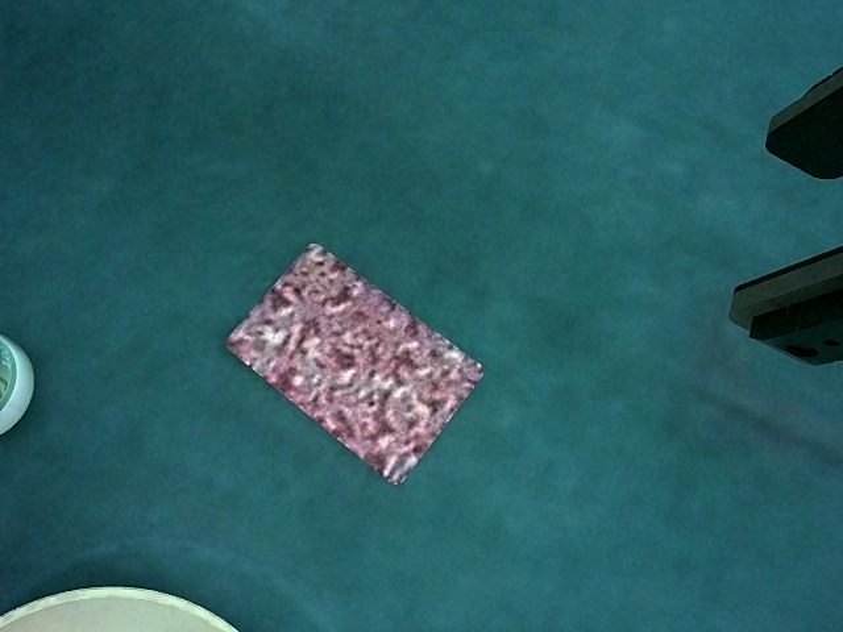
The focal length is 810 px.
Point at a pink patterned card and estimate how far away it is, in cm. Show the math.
Pixel: (336, 365)
Opposite edges: (268, 290), (442, 429)
Span in the image = √((442 - 268)² + (429 - 290)²) = 223 px
Real span ≈ 8.5 cm
Depth = focal length · real span / span in the image = 810 · 8.5 / 223 = 30.9 cm
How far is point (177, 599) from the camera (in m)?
0.223
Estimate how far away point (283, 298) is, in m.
0.312
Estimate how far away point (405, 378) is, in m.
0.305
